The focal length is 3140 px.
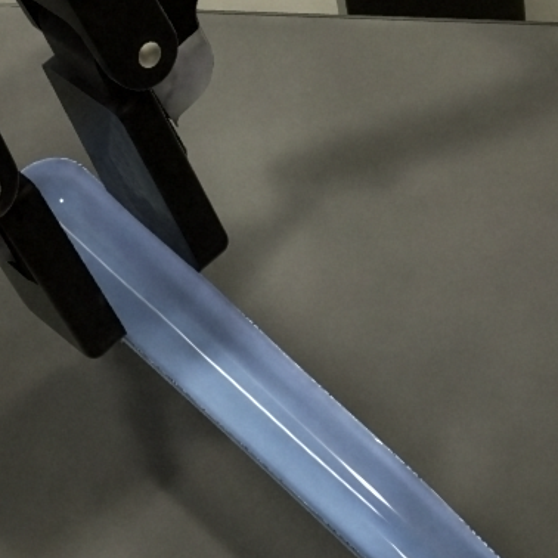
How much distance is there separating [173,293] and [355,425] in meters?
0.039

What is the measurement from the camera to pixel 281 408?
19.06 inches

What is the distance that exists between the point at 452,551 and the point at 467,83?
0.321 ft

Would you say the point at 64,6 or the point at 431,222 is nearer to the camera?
the point at 64,6

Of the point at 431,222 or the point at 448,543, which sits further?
the point at 431,222

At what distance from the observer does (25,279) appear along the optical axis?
481 millimetres

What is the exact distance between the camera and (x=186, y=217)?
484mm

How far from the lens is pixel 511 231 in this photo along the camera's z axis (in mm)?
519

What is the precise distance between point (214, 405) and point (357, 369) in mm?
35

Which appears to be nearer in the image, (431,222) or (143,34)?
(143,34)

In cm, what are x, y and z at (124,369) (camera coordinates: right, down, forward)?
(-2.5, 1.5, 51.5)

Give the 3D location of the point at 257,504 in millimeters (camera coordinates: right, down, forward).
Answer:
(-3, 36, 501)

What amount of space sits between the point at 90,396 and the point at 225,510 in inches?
1.21

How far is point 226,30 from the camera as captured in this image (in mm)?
544

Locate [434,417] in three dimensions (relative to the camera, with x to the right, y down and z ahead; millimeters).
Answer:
(25, 22, 505)

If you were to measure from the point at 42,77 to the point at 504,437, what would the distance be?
0.106 meters

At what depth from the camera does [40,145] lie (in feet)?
1.762

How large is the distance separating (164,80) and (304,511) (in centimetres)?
7.5

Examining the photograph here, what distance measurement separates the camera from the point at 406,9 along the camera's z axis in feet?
3.772

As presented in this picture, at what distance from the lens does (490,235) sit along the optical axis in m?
0.519

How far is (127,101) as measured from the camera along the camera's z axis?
1.538ft
